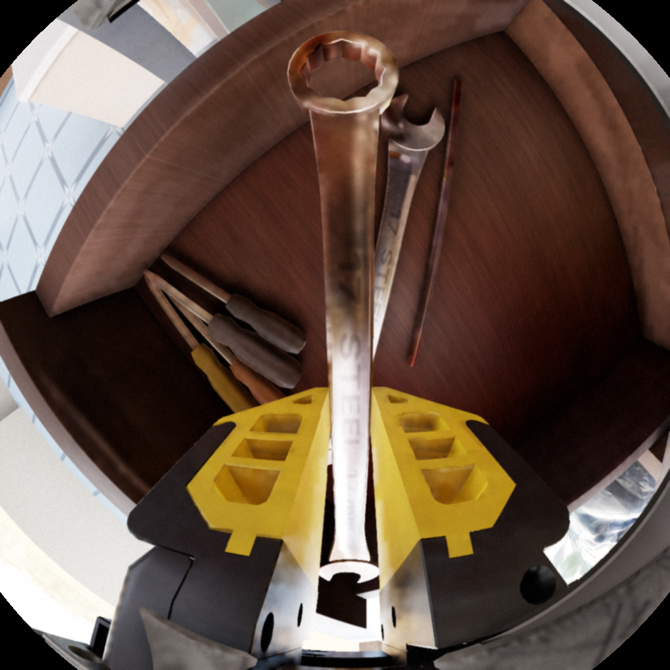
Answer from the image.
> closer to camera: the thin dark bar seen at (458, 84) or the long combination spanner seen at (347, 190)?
long combination spanner
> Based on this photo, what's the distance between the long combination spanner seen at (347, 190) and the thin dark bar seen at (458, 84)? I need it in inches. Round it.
6
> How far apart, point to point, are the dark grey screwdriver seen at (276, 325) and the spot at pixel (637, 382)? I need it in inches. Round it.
11
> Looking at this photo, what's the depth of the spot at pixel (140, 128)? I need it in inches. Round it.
3
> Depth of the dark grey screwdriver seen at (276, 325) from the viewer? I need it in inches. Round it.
7
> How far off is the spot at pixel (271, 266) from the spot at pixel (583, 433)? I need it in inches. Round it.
10
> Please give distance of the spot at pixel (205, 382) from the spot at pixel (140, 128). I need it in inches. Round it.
7
